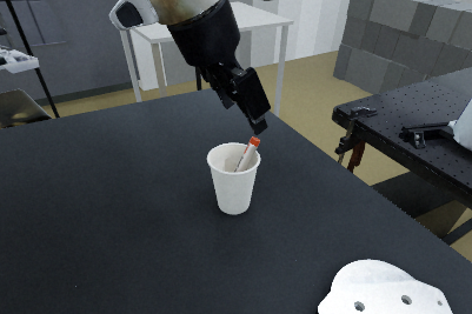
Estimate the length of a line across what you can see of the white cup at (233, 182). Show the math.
Physical span ~ 12.7 cm
Endpoints: (233, 143), (233, 213)
Span in the image = 213 - 143 = 70 px
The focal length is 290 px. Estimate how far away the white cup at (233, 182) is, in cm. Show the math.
Distance from the camera = focal length * physical span / span in the image = 290 * 12.7 / 70 = 52.6 cm
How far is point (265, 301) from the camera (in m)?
0.420
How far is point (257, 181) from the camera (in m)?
0.615
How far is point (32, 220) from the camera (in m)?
0.508
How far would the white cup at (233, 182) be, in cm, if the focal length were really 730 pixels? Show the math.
Distance from the camera = focal length * physical span / span in the image = 730 * 12.7 / 70 = 132.4 cm
